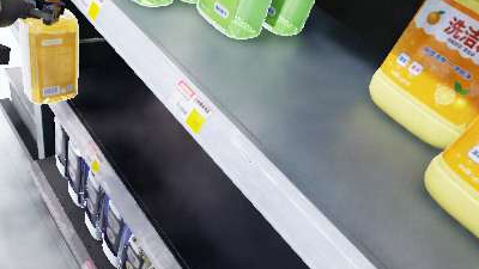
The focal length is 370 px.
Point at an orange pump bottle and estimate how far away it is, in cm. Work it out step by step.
Location: (48, 67)
Edge pixels: (21, 58), (77, 54)
Size in the image = √((77 - 21)² + (58 - 54)²) = 56 px
Physical size ≈ 10.1 cm
Distance from the camera = focal length · physical size / size in the image = 370 · 10.1 / 56 = 66.7 cm
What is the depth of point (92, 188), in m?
0.822
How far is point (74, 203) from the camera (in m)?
0.994
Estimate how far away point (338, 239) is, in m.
0.340
